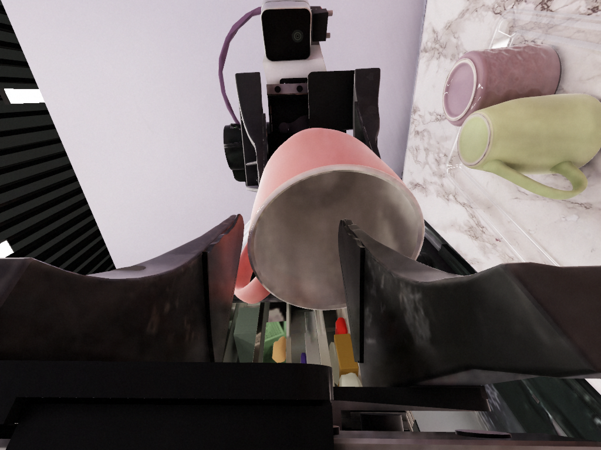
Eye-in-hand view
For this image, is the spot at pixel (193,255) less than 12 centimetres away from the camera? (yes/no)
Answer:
Yes
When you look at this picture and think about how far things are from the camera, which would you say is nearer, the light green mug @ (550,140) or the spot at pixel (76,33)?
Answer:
The light green mug @ (550,140)
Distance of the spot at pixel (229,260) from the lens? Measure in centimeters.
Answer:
About 12.3 centimetres
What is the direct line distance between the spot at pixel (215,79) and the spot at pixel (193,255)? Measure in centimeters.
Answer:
About 72.0 centimetres
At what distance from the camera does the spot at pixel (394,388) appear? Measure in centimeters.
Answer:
About 6.9 centimetres
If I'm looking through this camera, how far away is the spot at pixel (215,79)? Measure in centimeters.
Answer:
About 67.5 centimetres
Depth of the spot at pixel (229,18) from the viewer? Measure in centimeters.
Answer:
About 62.0 centimetres
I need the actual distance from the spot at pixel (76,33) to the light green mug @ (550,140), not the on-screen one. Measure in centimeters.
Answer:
About 92.8 centimetres
